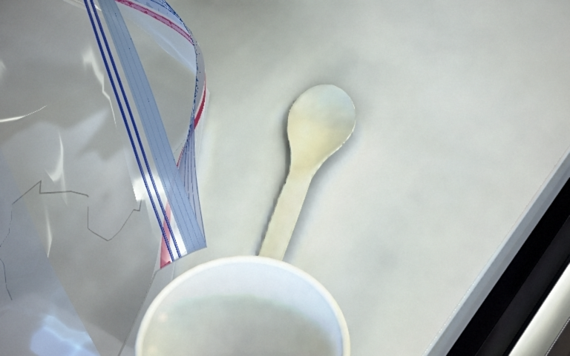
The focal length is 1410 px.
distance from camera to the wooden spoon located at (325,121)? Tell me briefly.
77.8 cm or so.

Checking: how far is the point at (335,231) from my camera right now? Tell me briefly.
74.0 cm or so.

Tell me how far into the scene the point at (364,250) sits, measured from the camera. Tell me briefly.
I'd estimate 73.4 cm.

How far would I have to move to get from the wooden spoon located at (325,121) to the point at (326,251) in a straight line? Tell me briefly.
About 8.2 cm apart.

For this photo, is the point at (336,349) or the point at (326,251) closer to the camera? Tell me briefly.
The point at (336,349), it seems.

